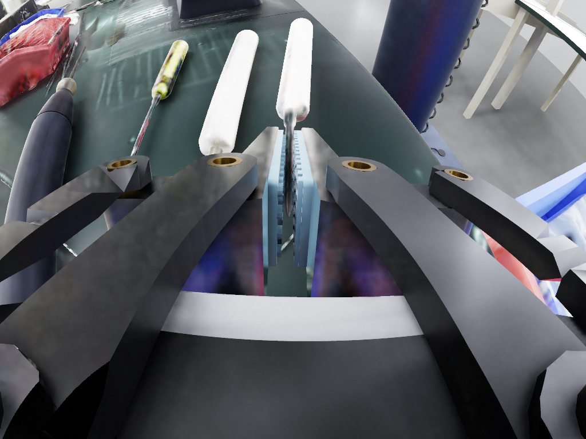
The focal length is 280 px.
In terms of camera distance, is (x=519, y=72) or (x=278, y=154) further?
(x=519, y=72)

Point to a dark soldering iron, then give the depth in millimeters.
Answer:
[33,168], 111 millimeters

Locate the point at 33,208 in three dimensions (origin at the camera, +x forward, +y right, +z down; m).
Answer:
(0.028, -0.036, -0.001)

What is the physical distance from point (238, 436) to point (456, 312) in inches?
0.65

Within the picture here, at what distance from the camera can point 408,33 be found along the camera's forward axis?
374 millimetres

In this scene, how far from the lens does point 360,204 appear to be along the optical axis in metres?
0.034

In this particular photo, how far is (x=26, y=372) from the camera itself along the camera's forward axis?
9mm

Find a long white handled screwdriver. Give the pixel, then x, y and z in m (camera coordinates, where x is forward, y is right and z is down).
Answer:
[222,136], at (0.139, -0.036, -0.043)

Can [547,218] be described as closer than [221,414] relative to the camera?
No

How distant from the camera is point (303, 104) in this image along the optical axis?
126mm

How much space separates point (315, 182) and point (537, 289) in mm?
320

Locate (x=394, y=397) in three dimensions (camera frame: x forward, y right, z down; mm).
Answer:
(16, 7, 12)

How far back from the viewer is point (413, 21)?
1.151ft

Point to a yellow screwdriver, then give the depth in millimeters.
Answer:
[165,89], 170 millimeters

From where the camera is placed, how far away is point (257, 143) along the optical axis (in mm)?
81

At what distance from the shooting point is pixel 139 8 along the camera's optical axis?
28.3 centimetres

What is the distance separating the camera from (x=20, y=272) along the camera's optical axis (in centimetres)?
8.6

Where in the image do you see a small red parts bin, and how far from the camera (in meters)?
[32, 62], 0.183 meters

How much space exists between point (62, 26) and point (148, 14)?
0.117 meters

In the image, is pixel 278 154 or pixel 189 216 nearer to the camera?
pixel 189 216

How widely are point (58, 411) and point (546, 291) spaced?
1.191 feet
